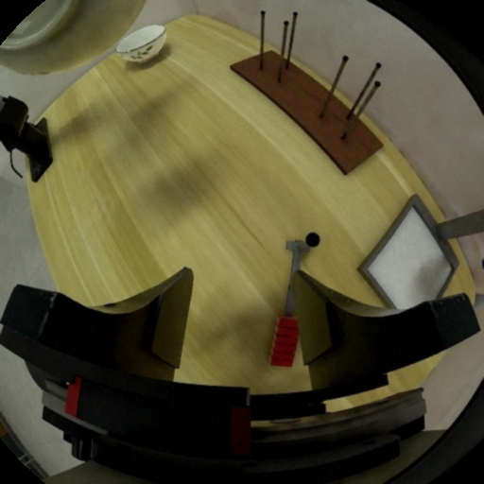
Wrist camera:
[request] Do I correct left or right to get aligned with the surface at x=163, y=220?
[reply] left
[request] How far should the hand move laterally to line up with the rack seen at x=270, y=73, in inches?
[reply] 1.9 to the right
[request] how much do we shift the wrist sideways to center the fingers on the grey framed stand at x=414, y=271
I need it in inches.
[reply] 9.8 to the right
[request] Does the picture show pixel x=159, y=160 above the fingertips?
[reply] yes
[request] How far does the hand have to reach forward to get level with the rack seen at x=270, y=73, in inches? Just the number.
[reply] 12.9
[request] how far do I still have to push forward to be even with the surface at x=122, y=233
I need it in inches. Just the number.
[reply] 4.1
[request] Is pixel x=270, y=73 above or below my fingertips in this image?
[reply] above
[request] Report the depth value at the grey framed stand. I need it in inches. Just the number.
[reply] 9.4
